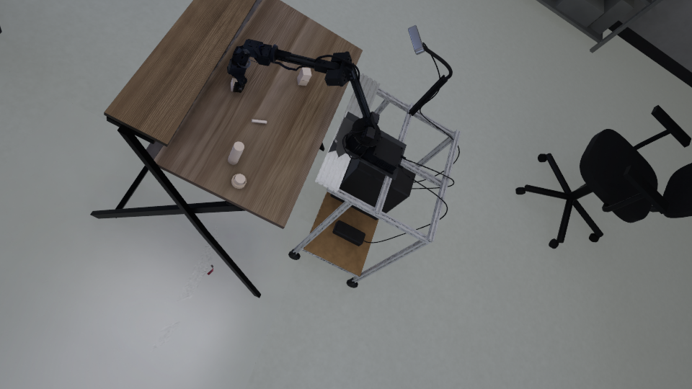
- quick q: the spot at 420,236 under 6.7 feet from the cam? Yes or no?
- Yes
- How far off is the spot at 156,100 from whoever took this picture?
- 4.0 feet
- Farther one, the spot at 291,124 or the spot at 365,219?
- The spot at 365,219
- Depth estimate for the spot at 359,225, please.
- 6.9 feet
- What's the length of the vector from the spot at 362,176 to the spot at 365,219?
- 1.0 feet
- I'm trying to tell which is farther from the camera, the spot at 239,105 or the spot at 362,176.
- The spot at 362,176
